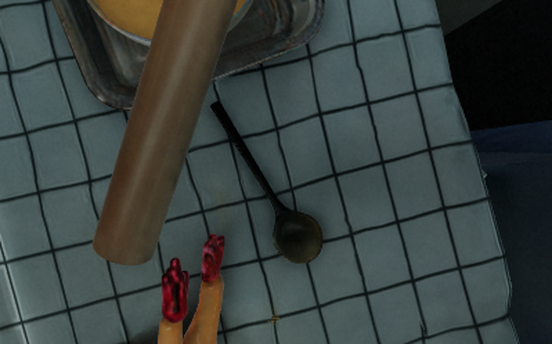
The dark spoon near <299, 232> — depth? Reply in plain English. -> 0.274 metres from the camera.
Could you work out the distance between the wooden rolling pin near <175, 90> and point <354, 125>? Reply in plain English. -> Just about 0.177 metres.
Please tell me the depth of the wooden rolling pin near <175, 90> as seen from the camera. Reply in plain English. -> It's about 0.131 metres away.
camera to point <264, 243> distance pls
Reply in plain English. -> Depth: 0.274 metres.
